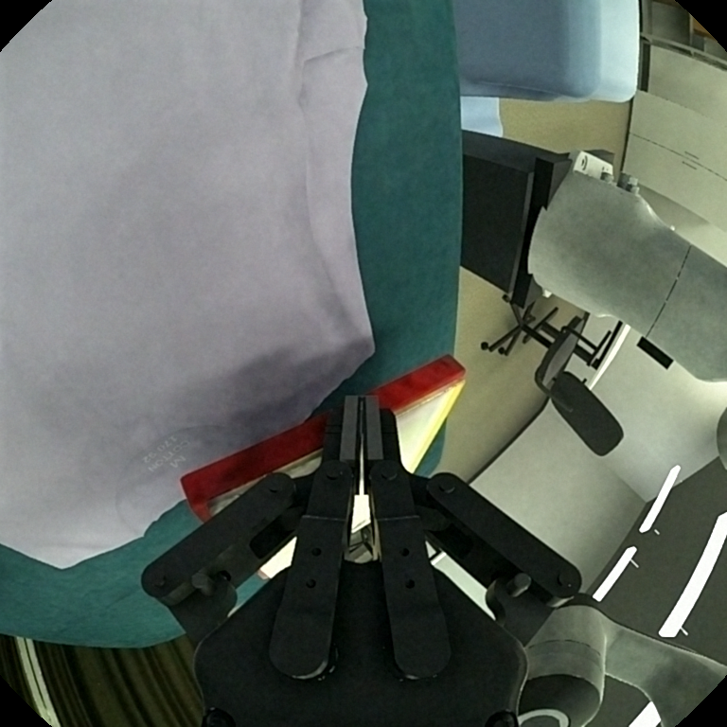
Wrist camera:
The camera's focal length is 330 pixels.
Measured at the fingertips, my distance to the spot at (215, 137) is 13 centimeters.
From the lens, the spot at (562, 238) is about 25 centimeters away.
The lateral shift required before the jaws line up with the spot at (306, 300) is 3 centimeters left.
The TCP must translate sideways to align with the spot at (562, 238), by 18 centimeters right.
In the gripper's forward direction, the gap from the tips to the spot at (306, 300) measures 6 centimeters.
